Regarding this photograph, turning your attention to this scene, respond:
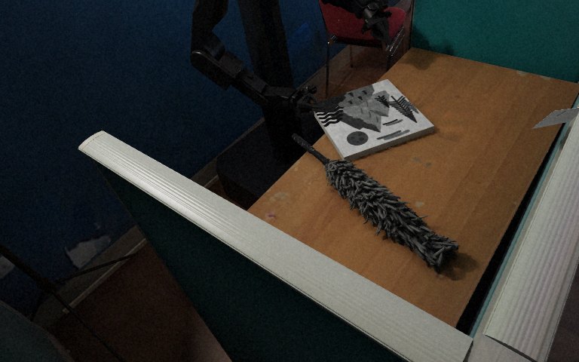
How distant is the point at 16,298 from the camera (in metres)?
1.63

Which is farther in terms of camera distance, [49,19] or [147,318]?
[147,318]

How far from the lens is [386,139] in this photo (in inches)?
46.87

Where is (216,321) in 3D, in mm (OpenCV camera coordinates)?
(-177, 341, 952)

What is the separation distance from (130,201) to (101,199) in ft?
4.07

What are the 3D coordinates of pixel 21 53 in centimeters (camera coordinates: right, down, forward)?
(-89.3, -42.6, 130.6)

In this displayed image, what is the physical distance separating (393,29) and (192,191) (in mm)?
2105

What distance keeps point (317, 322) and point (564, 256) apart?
0.863 feet

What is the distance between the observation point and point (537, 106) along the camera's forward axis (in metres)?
1.23

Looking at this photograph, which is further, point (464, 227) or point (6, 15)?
point (6, 15)

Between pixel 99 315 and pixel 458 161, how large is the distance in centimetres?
165.6

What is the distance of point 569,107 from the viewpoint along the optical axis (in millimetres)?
1204

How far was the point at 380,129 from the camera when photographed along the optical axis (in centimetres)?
122.7

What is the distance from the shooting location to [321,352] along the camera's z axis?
0.53 m

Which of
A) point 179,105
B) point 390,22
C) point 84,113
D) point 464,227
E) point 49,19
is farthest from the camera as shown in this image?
point 390,22

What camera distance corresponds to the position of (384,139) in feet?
3.92

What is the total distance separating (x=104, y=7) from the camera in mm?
1453
